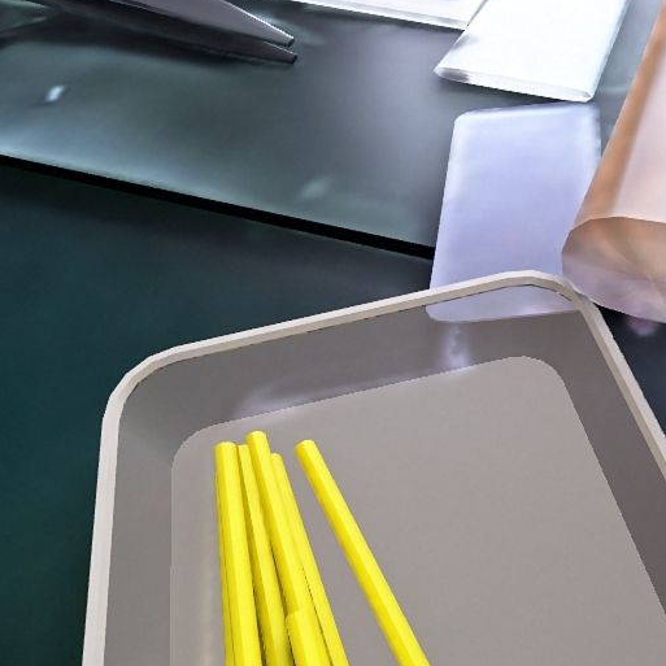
Q: In terms of distance to the camera, which is greater: the scissors at (175, 14) or the thin yellow stick at (400, 641)?
A: scissors
Q: What distance separates point (565, 179) from the camera? I need it in centimeters.
A: 13.8
Q: the camera and point (139, 190) less than 10 cm apart? True or false?
A: false
Q: Along the viewing direction, how far away is point (271, 552)? I need it in centimeters.
A: 10.1
Q: Along the viewing direction, how far away is point (264, 329)? I need it in centimeters.
A: 10.9
Q: Between the thin yellow stick at (400, 641) and the scissors at (175, 14), how far is it? I need it in centimeters.
A: 17.2
Q: how far away is point (268, 458) from the camera in this shot
I need it in centimeters.
A: 10.9
